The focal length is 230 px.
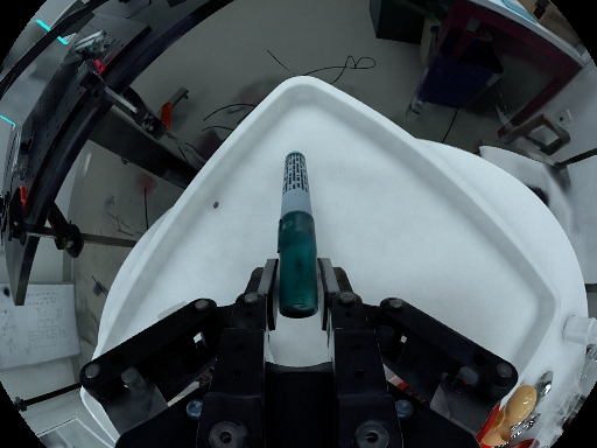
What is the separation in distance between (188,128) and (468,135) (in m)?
1.527

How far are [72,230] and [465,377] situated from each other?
40.4 centimetres

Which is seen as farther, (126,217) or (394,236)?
(126,217)

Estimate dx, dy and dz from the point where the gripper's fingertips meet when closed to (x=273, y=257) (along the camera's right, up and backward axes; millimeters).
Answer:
(-24, -4, -94)

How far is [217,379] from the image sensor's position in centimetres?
4.3

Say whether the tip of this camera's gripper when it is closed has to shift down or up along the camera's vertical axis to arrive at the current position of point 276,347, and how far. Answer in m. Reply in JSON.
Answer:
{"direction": "down", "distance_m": 0.095}

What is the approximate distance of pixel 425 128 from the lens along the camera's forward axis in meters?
0.968

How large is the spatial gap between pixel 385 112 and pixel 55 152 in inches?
47.47

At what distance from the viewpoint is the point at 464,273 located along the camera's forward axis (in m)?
0.196

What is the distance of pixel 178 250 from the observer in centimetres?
23.7

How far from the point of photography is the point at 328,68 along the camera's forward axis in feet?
3.547

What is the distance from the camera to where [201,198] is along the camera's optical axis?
22.8 centimetres

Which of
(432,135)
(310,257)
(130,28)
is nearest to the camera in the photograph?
(310,257)

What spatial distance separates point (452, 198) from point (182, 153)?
4.070 ft

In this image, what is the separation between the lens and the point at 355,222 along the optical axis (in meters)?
0.219

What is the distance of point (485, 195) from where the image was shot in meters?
0.209

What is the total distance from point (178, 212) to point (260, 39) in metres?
1.564

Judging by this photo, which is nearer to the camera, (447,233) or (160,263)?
(447,233)

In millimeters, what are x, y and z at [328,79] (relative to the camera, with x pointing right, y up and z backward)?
(159, 769, -1070)

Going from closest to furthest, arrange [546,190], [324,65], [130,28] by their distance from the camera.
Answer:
1. [130,28]
2. [546,190]
3. [324,65]

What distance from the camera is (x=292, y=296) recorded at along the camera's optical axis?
0.302 ft

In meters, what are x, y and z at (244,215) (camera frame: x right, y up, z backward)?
(-0.056, 0.009, -0.234)

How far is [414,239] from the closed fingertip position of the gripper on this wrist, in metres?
0.140

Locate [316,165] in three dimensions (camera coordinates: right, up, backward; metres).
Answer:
(0.019, 0.060, -0.233)

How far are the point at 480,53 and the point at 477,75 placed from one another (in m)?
0.242

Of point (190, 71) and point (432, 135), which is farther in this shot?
point (190, 71)

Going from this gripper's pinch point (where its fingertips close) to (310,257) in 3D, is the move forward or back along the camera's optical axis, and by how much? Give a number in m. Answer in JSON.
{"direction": "back", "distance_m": 0.022}
